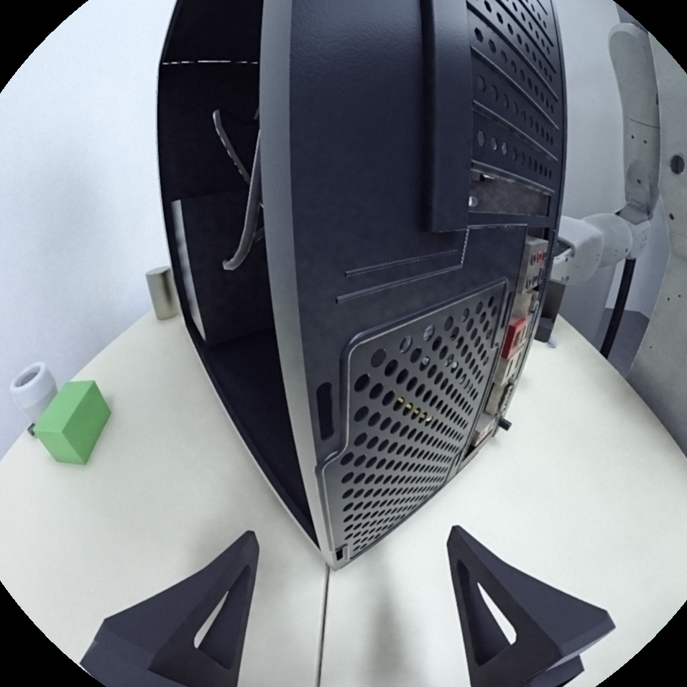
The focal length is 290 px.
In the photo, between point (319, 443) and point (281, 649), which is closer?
point (319, 443)

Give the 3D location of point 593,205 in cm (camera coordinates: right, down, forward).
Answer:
(106.1, -58.0, 82.8)

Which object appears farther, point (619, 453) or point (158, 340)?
point (158, 340)

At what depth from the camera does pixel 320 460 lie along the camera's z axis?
0.080 meters

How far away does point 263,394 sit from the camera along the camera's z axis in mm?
294

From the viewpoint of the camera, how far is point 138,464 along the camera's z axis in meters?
0.207

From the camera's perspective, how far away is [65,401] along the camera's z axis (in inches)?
7.88

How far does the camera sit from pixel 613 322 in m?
0.972

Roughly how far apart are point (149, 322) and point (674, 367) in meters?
0.836

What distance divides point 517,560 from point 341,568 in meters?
0.119

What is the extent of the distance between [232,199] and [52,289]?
37.6 centimetres

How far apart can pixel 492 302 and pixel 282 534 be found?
0.623ft

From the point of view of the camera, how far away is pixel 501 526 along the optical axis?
162mm

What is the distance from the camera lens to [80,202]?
34.2cm

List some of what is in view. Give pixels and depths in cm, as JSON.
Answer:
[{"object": "green box", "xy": [67, 440], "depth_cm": 17.4}, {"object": "black computer tower", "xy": [303, 201], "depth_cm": 4.6}]

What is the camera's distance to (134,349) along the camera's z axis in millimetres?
377

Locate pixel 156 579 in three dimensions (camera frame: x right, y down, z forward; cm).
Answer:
(-12.7, 15.9, 12.4)

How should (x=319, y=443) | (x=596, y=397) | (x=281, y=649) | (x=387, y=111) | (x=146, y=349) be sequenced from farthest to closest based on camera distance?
1. (x=146, y=349)
2. (x=596, y=397)
3. (x=281, y=649)
4. (x=319, y=443)
5. (x=387, y=111)
